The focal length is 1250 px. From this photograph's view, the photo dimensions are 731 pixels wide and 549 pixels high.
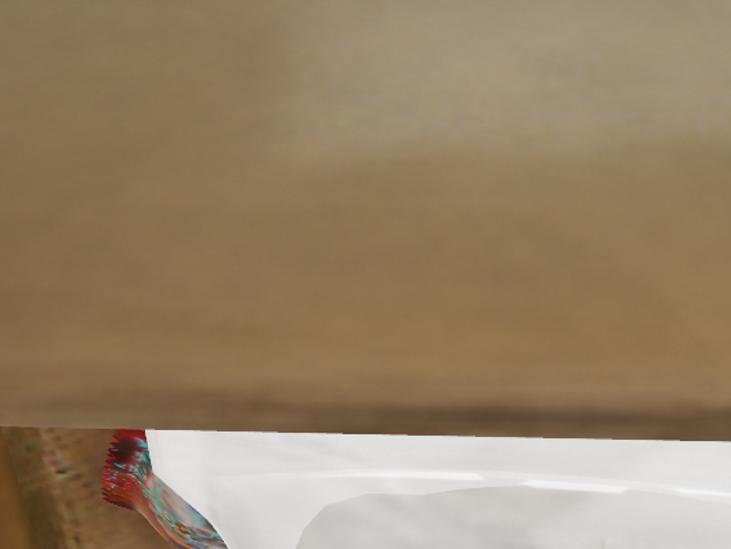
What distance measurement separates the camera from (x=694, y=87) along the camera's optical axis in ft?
0.26

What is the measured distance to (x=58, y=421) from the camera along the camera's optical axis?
0.203 feet

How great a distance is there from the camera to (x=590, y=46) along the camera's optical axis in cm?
8.4

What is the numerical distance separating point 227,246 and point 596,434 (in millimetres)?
23

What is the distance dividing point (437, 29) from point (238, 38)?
0.044 ft

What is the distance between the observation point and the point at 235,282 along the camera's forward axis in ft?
0.22

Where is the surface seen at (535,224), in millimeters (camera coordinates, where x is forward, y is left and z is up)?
(69, -9, 3)

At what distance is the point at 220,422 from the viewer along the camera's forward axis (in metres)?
0.06

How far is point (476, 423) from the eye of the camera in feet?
0.20

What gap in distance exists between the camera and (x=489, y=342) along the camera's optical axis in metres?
0.06

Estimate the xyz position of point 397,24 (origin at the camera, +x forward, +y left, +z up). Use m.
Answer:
(0.087, -0.002, 0.017)

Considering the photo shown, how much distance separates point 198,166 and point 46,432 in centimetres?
11.4

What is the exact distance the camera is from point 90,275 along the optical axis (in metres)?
0.07

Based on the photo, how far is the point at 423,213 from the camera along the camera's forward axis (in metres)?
0.07

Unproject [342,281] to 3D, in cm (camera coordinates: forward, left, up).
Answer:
(6.6, 0.1, 0.0)
